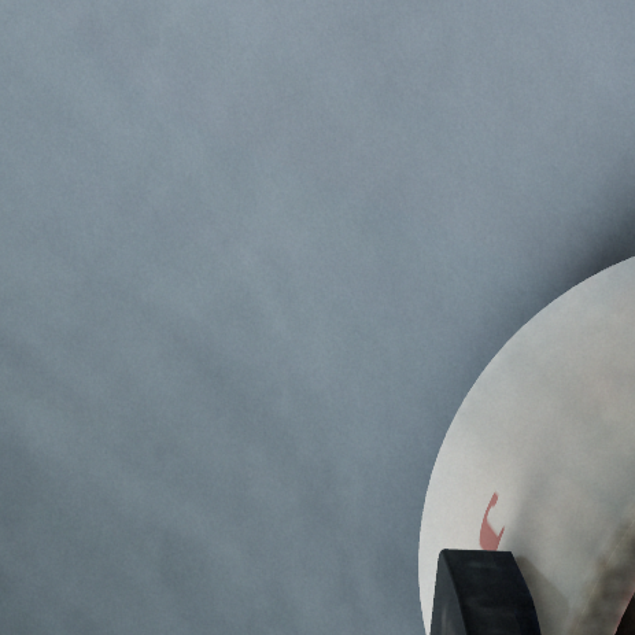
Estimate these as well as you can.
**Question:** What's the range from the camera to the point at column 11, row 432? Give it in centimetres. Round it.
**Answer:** 26

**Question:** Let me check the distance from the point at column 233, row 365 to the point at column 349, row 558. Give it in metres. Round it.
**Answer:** 0.04

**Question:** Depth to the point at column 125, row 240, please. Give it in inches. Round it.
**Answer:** 10

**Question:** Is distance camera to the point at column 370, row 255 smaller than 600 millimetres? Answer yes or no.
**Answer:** yes

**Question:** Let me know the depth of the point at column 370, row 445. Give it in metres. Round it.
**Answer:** 0.26

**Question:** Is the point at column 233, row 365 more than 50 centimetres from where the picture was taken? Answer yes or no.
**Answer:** no

